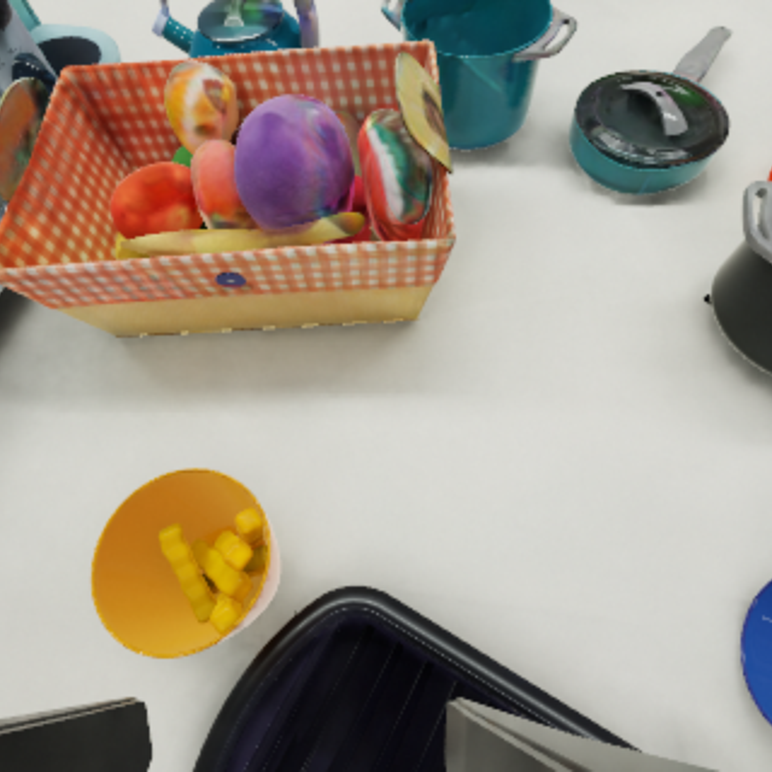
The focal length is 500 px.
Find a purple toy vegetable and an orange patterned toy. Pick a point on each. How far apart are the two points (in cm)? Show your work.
Purple toy vegetable: at (307, 145), depth ≈ 28.0 cm
Orange patterned toy: at (186, 95), depth ≈ 31.7 cm
Offset across the image ≈ 9.5 cm
Depth offset = 31.7 - 28.0 = 3.7 cm
Distance = sqrt(offset across the image^2 + depth offset^2) = sqrt(9.5^2 + 3.7^2) = 10.2 cm
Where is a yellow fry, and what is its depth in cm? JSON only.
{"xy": [225, 582], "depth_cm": 24.5}
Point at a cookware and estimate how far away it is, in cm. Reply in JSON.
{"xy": [691, 114], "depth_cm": 39.0}
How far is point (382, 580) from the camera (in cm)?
28.1
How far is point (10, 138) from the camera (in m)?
0.289
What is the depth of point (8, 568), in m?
0.298
